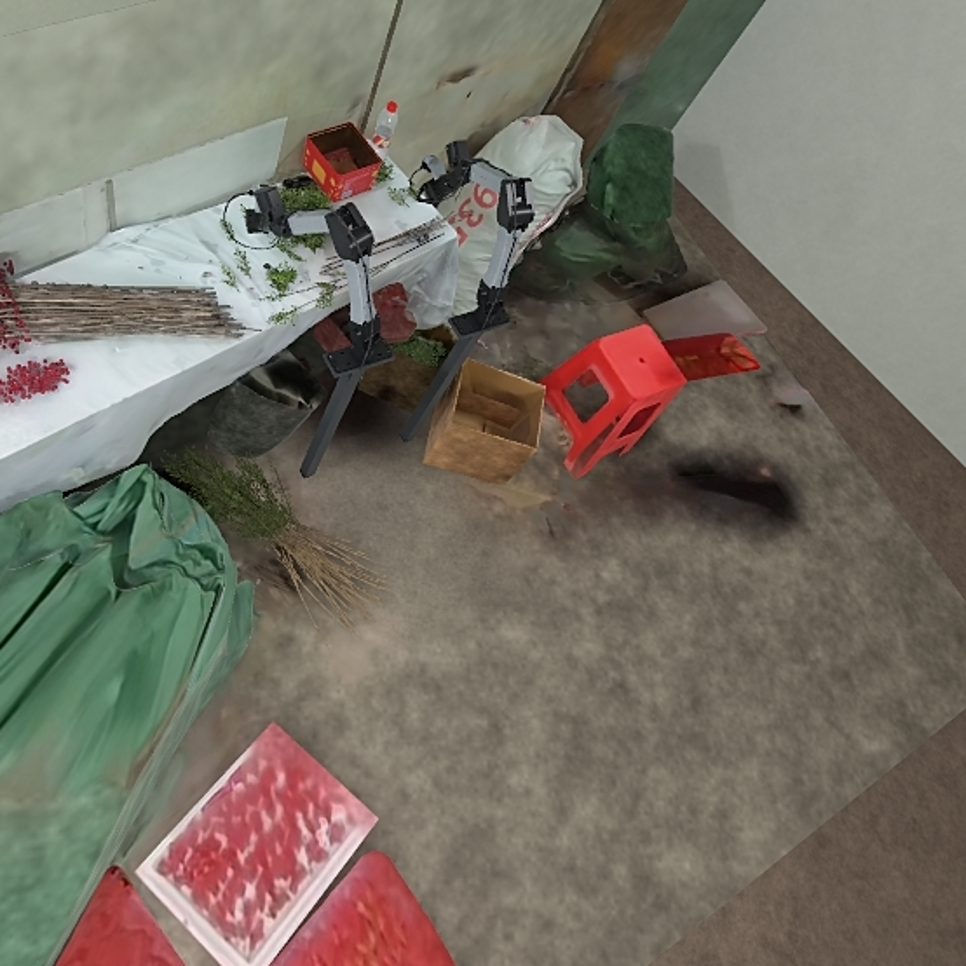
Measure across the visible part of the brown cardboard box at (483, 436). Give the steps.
Real span ≈ 43.1 cm
Opposite edges: (472, 477), (502, 371)
Span in the image = √((502 - 472)² + (477 - 371)²) = 110 px
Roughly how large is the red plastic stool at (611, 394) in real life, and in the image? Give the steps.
Real span ≈ 49.5 cm
Opposite edges: (563, 428), (669, 355)
Span in the image = √((669 - 563)² + (428 - 355)²) = 129 px
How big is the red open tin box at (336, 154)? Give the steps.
Real span ≈ 24.0 cm
Opposite edges: (317, 131), (365, 191)
Span in the image = √((365 - 317)² + (191 - 131)²) = 77 px
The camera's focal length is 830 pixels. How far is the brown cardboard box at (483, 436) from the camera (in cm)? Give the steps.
Depth = focal length × real span / span in the image = 830 × 43.1 / 110 = 325.2 cm
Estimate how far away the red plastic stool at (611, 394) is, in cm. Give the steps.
Depth = focal length × real span / span in the image = 830 × 49.5 / 129 = 318.5 cm
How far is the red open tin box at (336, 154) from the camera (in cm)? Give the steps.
Depth = focal length × real span / span in the image = 830 × 24.0 / 77 = 258.7 cm
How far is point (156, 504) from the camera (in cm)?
229.3
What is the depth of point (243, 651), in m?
2.759
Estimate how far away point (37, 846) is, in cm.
203.3
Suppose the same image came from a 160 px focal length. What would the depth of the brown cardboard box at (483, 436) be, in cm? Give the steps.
Depth = focal length × real span / span in the image = 160 × 43.1 / 110 = 62.7 cm
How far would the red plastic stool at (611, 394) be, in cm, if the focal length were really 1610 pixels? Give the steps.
Depth = focal length × real span / span in the image = 1610 × 49.5 / 129 = 617.8 cm
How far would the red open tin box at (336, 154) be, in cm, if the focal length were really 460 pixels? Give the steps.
Depth = focal length × real span / span in the image = 460 × 24.0 / 77 = 143.4 cm
